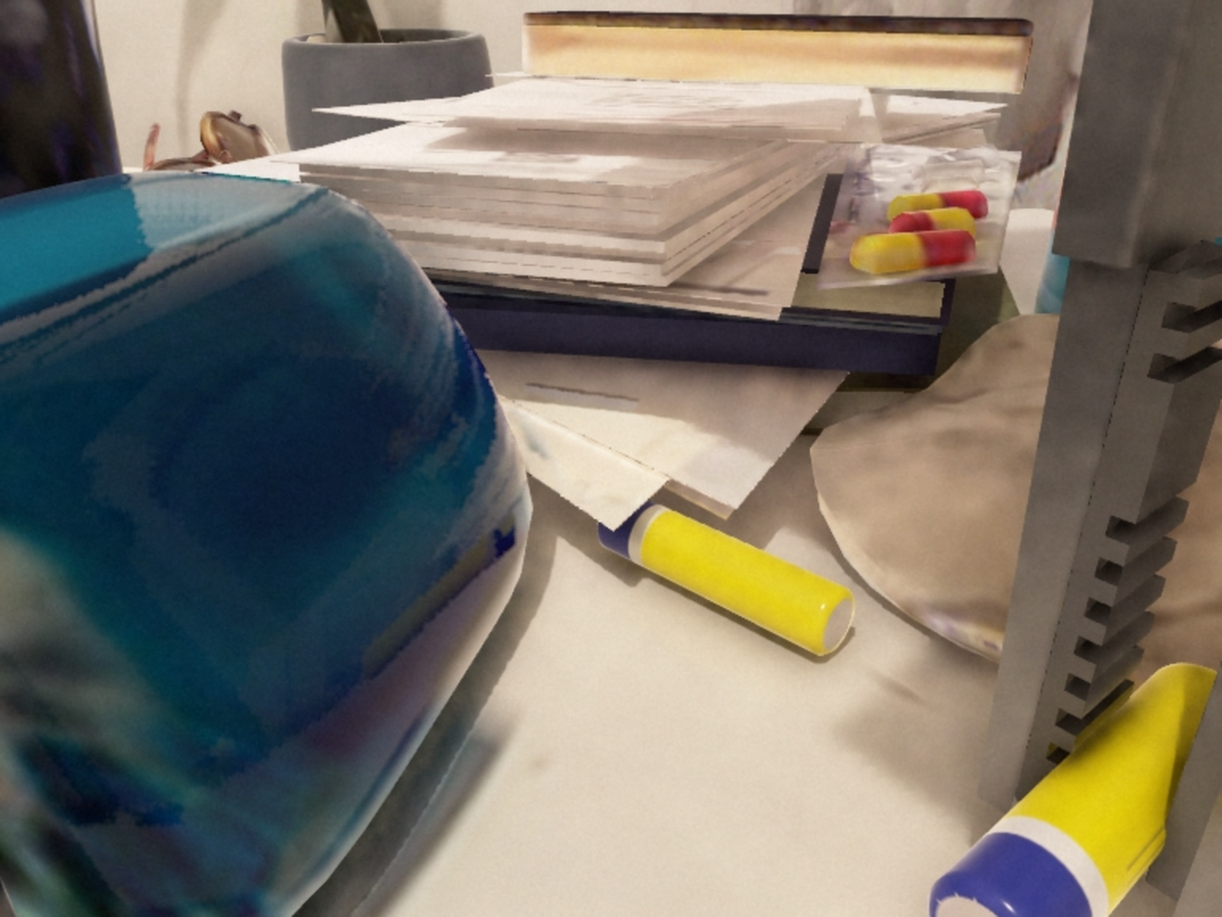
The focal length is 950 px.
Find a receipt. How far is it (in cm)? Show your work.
Pixel: (696, 96)
Endpoints: (452, 99), (852, 107)
Apparent span = √((852 - 452)² + (107 - 99)²) = 400 px
Physical span ≈ 7.7 cm
Depth = focal length × physical span / apparent span = 950 × 7.7 / 400 = 18.3 cm
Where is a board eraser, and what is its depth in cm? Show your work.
Pixel: (565, 40)
Endpoints: (522, 47), (1029, 55)
Apparent span = √((1029 - 522)² + (55 - 47)²) = 507 px
Physical span ≈ 13.8 cm
Depth = focal length × physical span / apparent span = 950 × 13.8 / 507 = 25.9 cm
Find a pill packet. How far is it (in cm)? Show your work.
Pixel: (936, 218)
Endpoints: (832, 216), (1008, 218)
Apparent span = √((1008 - 832)² + (218 - 216)²) = 176 px
Physical span ≈ 3.5 cm
Depth = focal length × physical span / apparent span = 950 × 3.5 / 176 = 18.9 cm
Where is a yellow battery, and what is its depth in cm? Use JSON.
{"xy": [689, 559], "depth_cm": 14.3}
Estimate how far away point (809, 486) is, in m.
0.180
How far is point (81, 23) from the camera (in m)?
0.228
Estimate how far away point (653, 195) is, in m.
0.140
